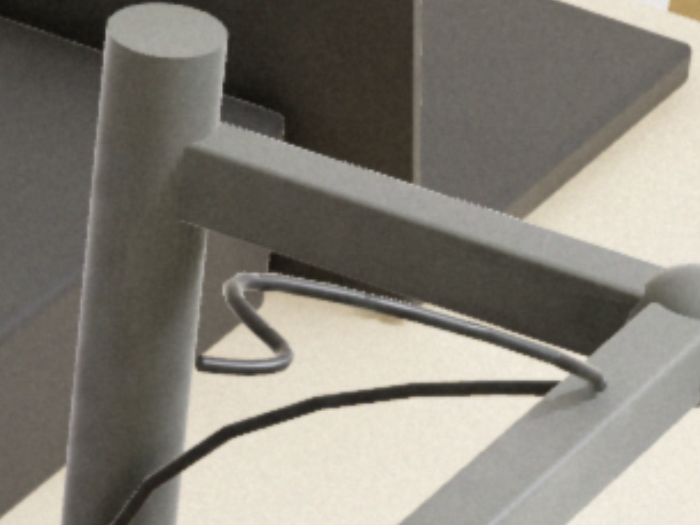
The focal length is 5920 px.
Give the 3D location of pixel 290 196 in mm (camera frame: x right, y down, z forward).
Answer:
(-17, -18, 1642)

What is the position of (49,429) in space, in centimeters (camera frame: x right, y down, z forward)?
(-11.0, 6.1, 216.6)

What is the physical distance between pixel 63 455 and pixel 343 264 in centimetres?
55.5

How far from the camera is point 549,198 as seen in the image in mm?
2418

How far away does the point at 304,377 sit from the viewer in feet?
7.457

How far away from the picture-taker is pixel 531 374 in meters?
2.292

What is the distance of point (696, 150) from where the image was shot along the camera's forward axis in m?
2.467

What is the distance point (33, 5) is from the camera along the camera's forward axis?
7.598 feet

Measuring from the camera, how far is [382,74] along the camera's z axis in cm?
224.1

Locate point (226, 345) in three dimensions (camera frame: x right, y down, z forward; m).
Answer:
(-0.048, 0.032, 2.288)

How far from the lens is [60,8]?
90.89 inches

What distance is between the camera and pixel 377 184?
164.2 centimetres

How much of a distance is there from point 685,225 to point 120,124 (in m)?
0.784

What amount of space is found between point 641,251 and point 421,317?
92.3cm

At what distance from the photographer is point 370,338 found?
7.559 feet

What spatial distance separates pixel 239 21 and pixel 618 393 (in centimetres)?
73.6
